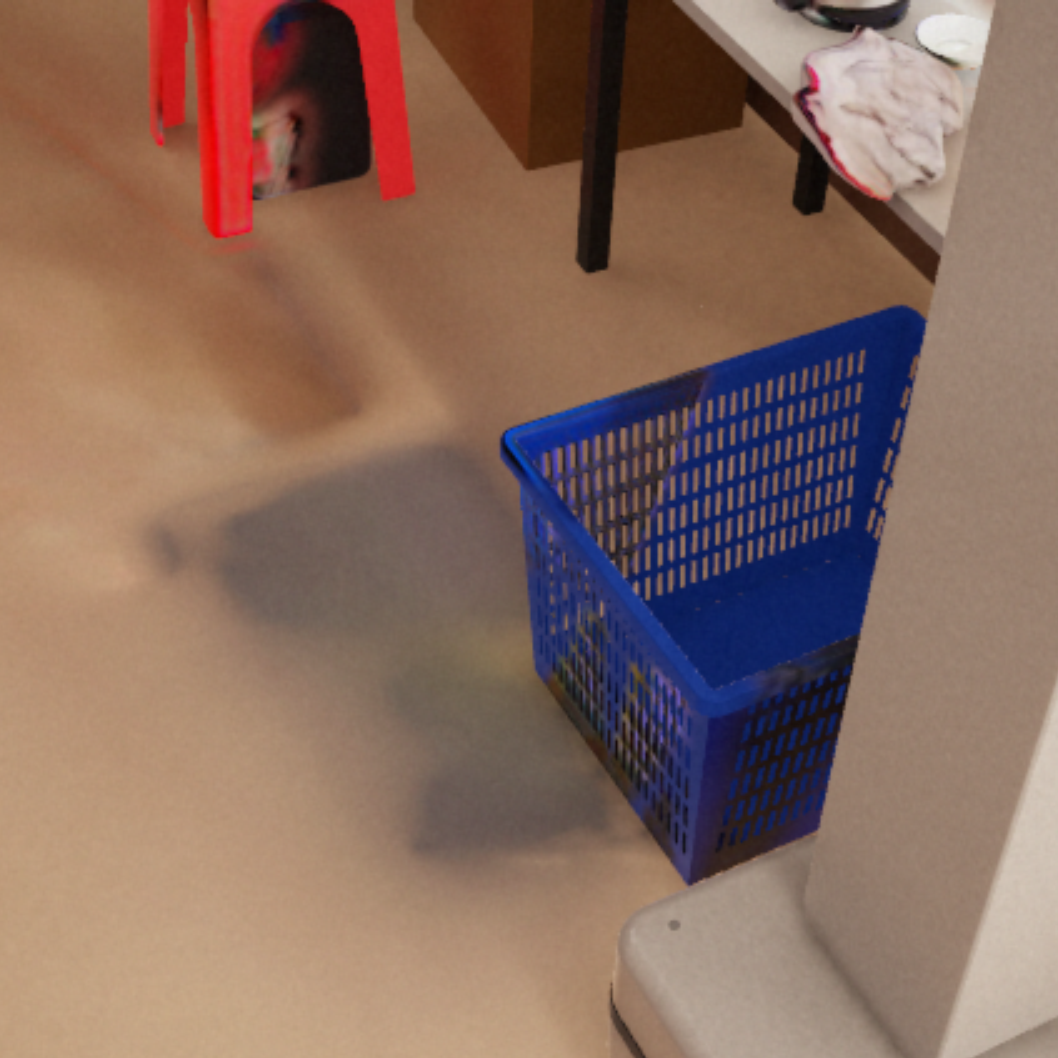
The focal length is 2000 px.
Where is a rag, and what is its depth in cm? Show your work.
Pixel: (871, 146)
Edge pixels: (800, 81), (942, 142)
Apparent size = √((942 − 800)² + (142 − 81)²) = 155 px
Real size ≈ 17.7 cm
Distance from the camera = focal length × real size / apparent size = 2000 × 17.7 / 155 = 228.4 cm
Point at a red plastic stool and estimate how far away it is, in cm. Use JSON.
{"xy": [228, 203], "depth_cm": 321.9}
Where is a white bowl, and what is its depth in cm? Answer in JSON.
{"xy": [966, 38], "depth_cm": 238.7}
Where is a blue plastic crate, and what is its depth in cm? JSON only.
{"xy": [729, 714], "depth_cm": 212.7}
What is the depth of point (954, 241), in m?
1.42
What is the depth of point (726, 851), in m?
2.35
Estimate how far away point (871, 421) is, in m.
2.65
